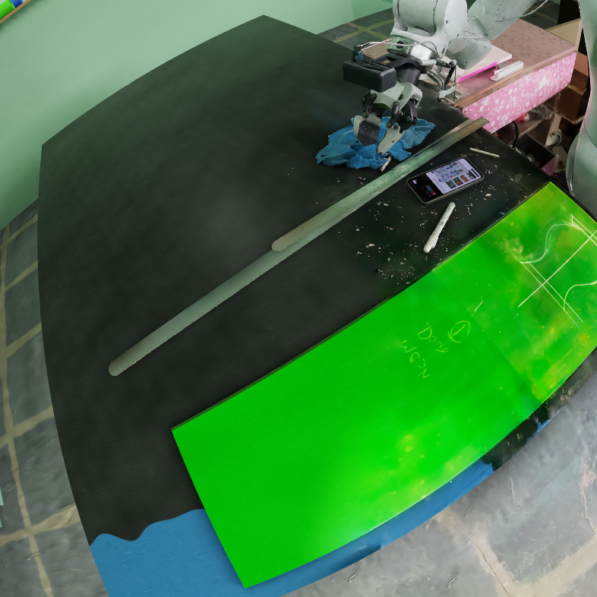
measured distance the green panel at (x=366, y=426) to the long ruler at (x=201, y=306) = 15.2 in.
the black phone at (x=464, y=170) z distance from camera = 28.1 in.
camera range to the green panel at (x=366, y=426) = 21.3 in.
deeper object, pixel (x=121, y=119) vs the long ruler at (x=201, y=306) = Pixel (x=121, y=119).
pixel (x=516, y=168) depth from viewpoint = 27.5 in.
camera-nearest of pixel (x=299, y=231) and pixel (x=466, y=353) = Pixel (x=466, y=353).
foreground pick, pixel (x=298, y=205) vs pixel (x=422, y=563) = Pixel (x=298, y=205).
